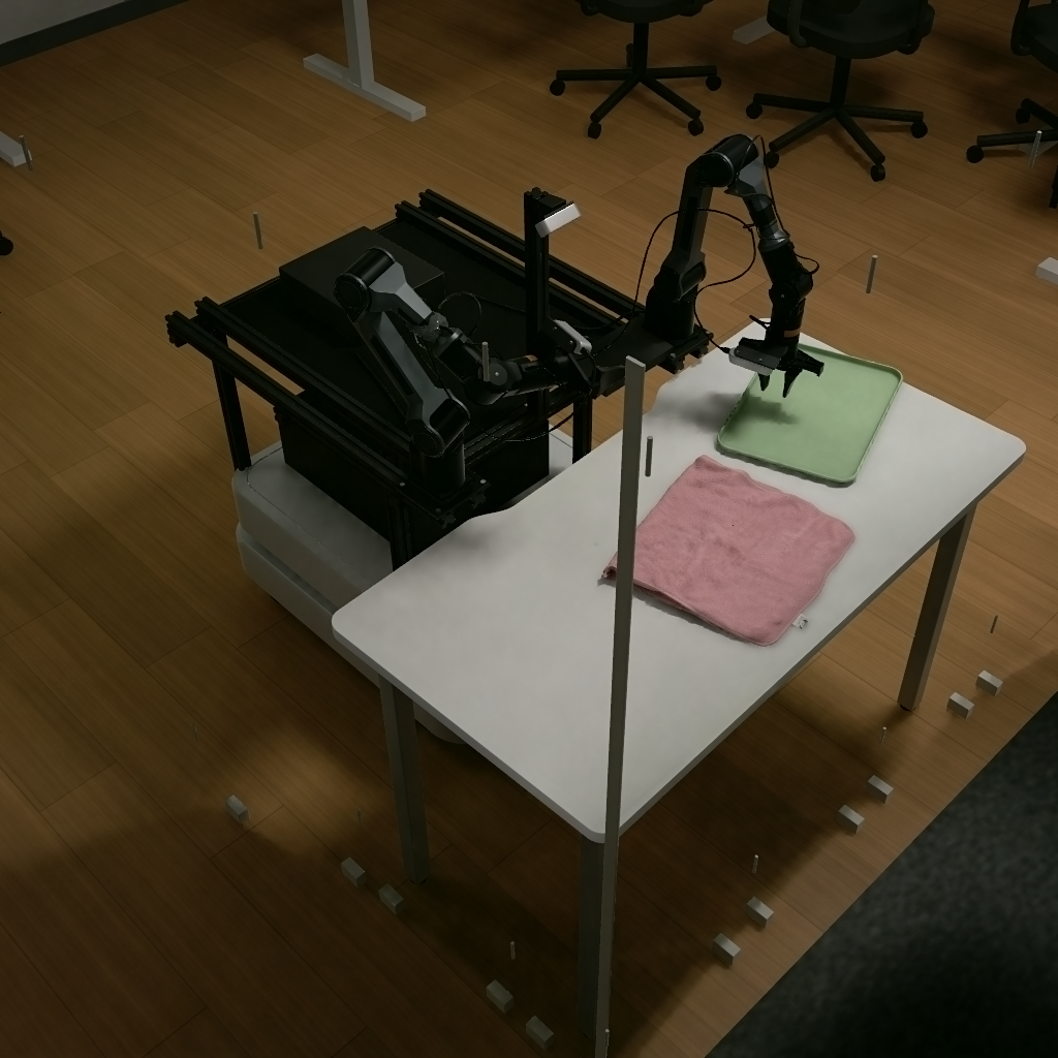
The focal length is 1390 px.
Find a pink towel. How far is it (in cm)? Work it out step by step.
Pixel: (726, 562)
Edge pixels: (651, 511), (820, 592)
Apparent size = sqrt((820 - 651)^2 + (592 - 511)^2) = 187 px
True size: about 32.9 cm
Distance from the camera = focal length * true size / apparent size = 1390 * 32.9 / 187 = 244.6 cm
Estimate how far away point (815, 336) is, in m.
4.090
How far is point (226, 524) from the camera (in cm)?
353.2
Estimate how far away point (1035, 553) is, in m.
3.419
